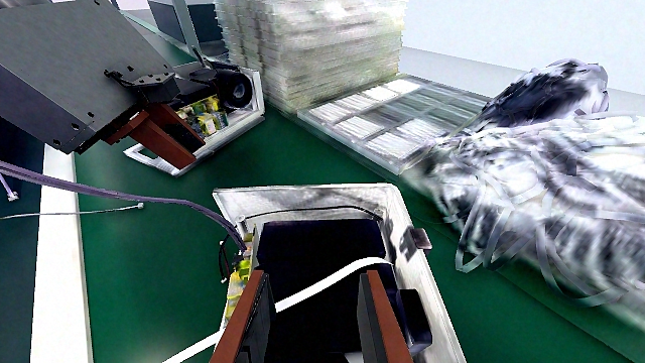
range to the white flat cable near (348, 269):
162 mm.
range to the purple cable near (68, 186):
141 mm.
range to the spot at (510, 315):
247 mm.
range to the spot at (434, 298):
140 mm.
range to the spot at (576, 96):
408 mm.
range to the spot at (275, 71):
549 mm.
